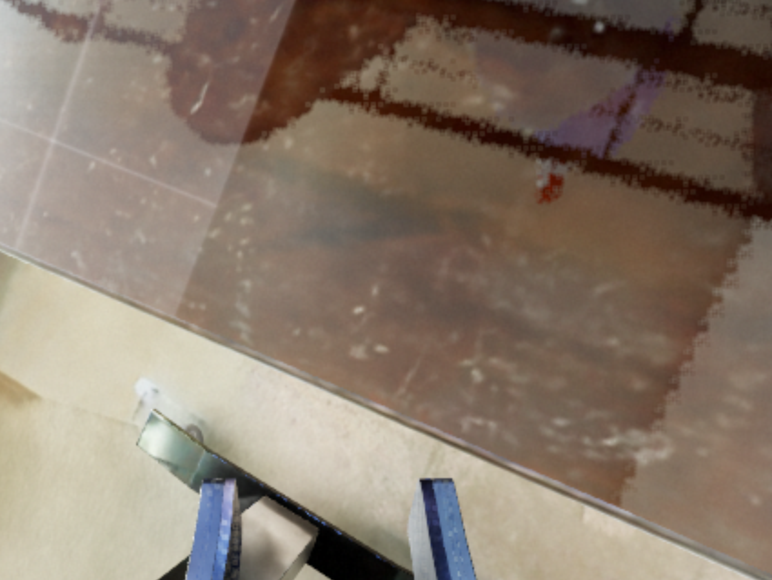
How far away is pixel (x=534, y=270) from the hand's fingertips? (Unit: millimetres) 72 mm
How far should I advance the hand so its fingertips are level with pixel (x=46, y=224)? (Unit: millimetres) 87 mm
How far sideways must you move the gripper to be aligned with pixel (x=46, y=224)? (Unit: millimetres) 89 mm left
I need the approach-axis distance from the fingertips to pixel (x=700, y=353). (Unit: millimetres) 19 mm
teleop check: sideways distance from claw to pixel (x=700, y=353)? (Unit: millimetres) 82 mm right
